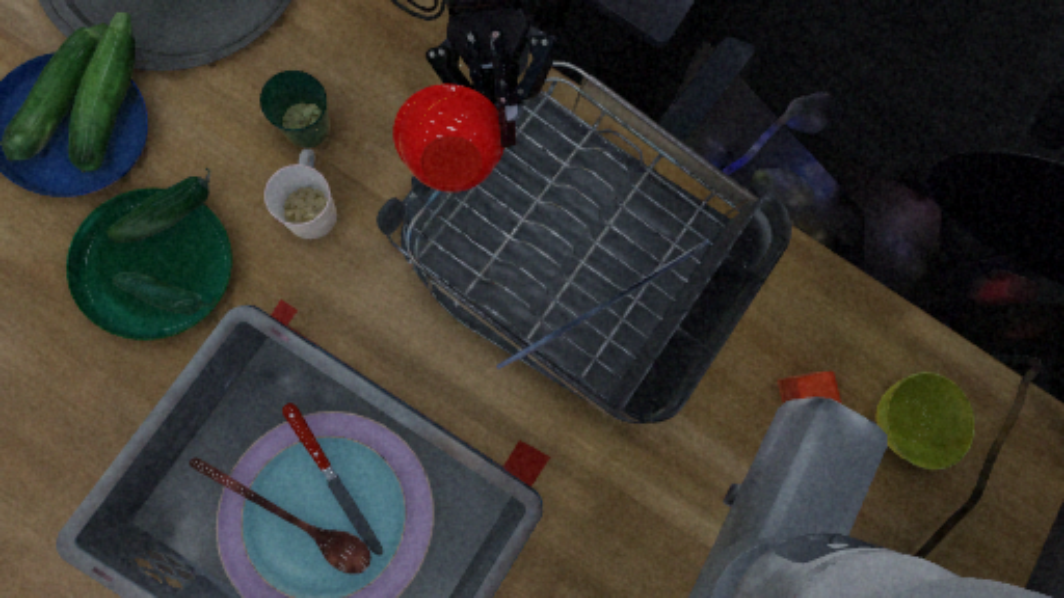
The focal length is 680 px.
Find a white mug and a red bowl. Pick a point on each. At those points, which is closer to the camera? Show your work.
White mug: at (281, 177), depth ≈ 79.7 cm
Red bowl: at (435, 119), depth ≈ 61.3 cm
Compare the depths: 61.3 < 79.7
Closer: red bowl
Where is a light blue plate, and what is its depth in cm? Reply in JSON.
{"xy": [285, 567], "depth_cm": 78.9}
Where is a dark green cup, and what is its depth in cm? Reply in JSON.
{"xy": [287, 94], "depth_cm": 83.9}
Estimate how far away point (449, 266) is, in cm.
85.0
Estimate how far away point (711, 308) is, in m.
0.85
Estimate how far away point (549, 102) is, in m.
0.89
